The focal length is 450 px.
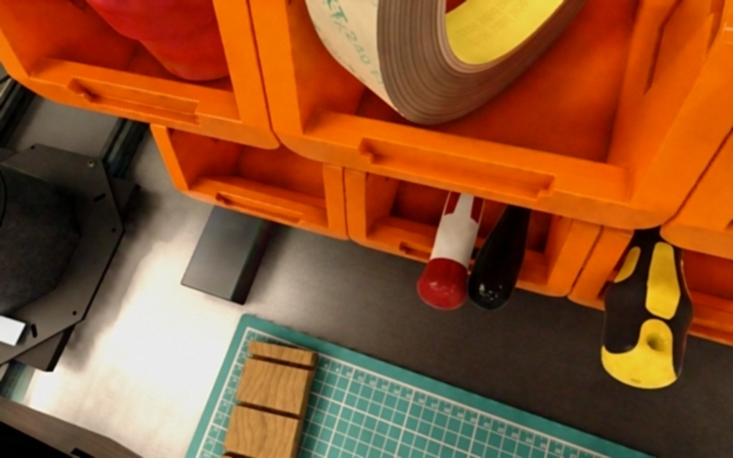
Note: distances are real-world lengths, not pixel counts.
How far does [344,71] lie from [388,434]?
0.929 feet

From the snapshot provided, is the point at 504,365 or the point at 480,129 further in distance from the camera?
the point at 504,365

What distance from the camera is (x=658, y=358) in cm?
15.4

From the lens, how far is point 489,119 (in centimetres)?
15.3

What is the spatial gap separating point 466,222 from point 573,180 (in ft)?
0.294

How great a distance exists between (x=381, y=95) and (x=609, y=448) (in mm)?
317

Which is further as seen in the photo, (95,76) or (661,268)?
(661,268)

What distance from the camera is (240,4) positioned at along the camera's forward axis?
0.349 ft

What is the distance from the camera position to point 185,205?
1.433 ft

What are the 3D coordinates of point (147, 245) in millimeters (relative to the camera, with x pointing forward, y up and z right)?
(430, -16, -211)

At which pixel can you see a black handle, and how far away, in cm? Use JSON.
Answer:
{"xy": [504, 236], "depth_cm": 19.2}

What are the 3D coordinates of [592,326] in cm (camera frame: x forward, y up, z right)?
(33.6, -7.4, 17.1)

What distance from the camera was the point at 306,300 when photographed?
15.12 inches

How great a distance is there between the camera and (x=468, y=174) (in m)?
0.125

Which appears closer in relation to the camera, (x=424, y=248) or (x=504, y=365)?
(x=424, y=248)

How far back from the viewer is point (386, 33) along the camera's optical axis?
88 millimetres

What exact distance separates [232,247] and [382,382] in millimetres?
169

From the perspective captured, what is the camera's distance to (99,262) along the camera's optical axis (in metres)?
0.401

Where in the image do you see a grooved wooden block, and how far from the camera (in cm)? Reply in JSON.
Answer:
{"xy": [260, 412], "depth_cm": 34.1}
